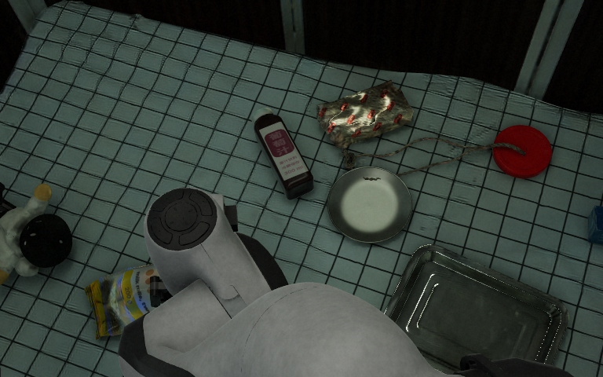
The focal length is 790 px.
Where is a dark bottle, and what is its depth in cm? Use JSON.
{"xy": [283, 144], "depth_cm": 127.5}
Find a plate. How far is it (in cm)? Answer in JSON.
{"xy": [391, 201], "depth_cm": 127.3}
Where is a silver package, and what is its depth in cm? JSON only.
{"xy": [352, 126], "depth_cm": 130.1}
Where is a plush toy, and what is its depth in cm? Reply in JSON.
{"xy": [38, 240], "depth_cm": 118.2}
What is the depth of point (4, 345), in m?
1.204
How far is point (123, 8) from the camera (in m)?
1.507
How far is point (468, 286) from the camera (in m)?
1.204
